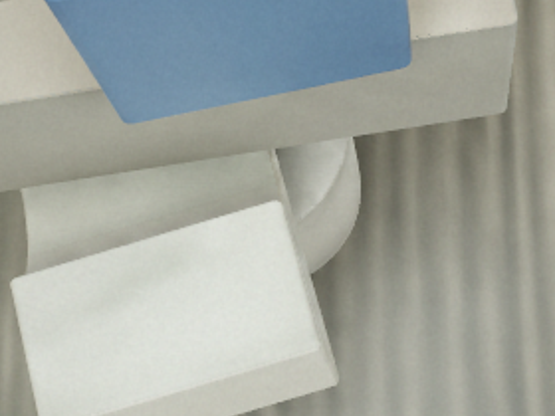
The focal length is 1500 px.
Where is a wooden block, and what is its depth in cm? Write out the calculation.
Location: (203, 258)
Opposite edges: (20, 330), (308, 268)
Span in the image = √((308 − 20)² + (330 − 268)²) = 295 px
Real span ≈ 3.0 cm
Distance = focal length × real span ÷ span in the image = 1500 × 3.0 ÷ 295 = 15.3 cm
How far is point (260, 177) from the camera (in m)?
0.167
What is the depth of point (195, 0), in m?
0.119
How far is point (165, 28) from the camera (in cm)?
12.2
